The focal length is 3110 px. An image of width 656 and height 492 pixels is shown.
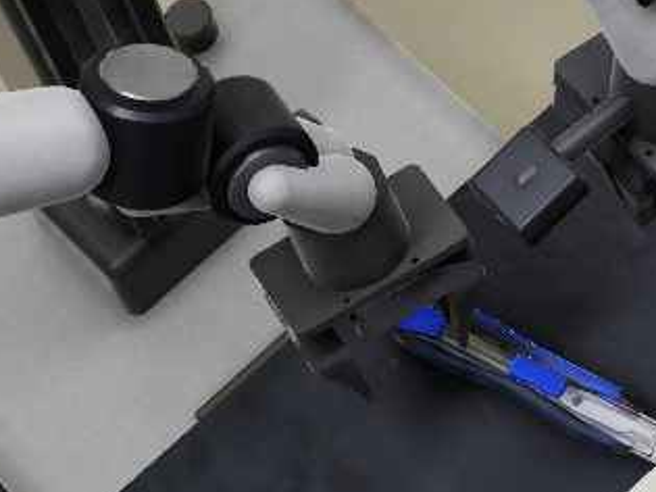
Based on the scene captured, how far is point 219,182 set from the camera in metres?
1.48

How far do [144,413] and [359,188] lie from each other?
0.91 m

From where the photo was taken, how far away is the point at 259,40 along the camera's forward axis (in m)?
2.52

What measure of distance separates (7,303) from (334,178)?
0.99m

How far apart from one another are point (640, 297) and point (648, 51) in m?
0.27

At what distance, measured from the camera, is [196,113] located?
1442 millimetres

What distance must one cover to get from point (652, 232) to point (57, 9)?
537 mm

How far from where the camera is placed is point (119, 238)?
2.37 meters

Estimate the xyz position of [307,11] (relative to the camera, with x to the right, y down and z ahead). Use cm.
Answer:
(-1.7, -19.0, 252.1)

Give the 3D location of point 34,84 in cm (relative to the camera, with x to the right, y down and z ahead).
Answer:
(-20.3, -11.2, 216.8)

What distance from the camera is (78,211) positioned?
7.814 feet

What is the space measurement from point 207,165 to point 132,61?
6.2 cm

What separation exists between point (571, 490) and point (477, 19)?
1113 millimetres

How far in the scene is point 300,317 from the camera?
1561mm

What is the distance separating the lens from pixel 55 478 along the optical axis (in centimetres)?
238.7

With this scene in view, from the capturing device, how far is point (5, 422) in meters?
2.41

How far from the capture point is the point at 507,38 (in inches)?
106.71

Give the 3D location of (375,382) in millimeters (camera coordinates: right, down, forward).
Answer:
(26, 75, 1705)
